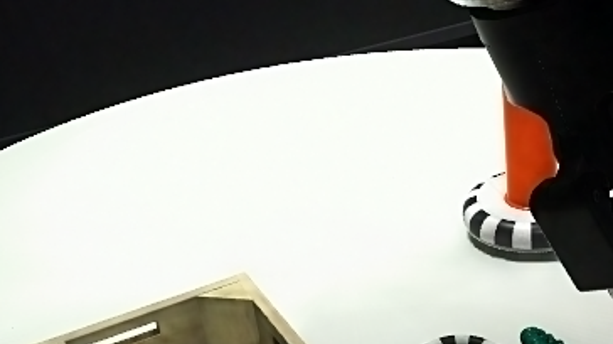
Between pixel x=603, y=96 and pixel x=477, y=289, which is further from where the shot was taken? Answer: Pixel x=477, y=289
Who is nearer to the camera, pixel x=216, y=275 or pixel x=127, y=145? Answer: Pixel x=216, y=275
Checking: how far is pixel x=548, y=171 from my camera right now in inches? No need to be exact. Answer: 30 inches
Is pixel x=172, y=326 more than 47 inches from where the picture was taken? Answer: No
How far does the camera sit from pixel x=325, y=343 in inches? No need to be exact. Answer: 28 inches
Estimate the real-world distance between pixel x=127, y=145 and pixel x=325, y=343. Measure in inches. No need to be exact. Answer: 16 inches
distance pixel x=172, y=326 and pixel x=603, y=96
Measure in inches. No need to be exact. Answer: 13 inches
